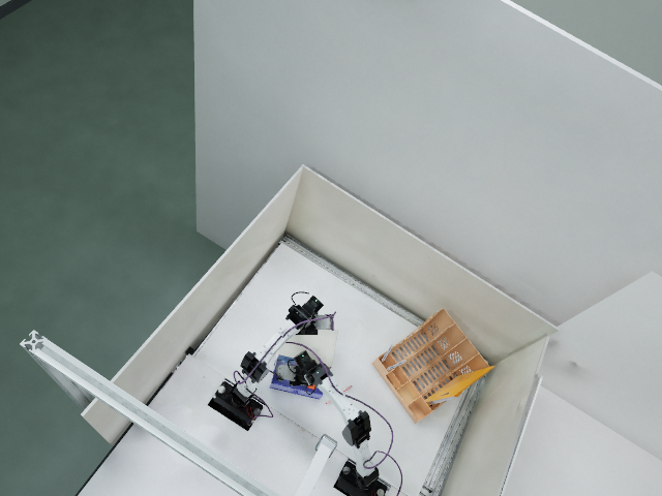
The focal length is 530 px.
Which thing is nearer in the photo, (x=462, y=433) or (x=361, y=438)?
(x=361, y=438)

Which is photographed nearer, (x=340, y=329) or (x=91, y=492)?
(x=91, y=492)

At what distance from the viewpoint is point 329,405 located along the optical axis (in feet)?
7.500

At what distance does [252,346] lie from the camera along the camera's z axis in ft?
7.668

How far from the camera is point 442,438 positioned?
2323mm

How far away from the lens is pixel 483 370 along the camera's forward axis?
87.69 inches

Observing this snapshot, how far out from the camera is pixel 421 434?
7.586 ft

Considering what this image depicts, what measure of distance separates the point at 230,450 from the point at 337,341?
26.03 inches

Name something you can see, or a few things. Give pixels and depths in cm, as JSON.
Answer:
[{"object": "light brown desk organizer", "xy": [402, 393], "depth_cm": 238.1}]

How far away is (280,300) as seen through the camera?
247.0cm

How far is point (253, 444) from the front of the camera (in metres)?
2.141

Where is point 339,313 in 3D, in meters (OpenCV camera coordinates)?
(0.042, 0.313, 2.502)

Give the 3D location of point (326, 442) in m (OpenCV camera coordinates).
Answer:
(-0.011, 0.468, 1.261)

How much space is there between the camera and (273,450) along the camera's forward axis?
2148 mm

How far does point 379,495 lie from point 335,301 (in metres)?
0.864

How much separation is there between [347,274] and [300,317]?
786 mm

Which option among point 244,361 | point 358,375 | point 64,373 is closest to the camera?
point 64,373

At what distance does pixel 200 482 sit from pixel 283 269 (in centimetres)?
99.4
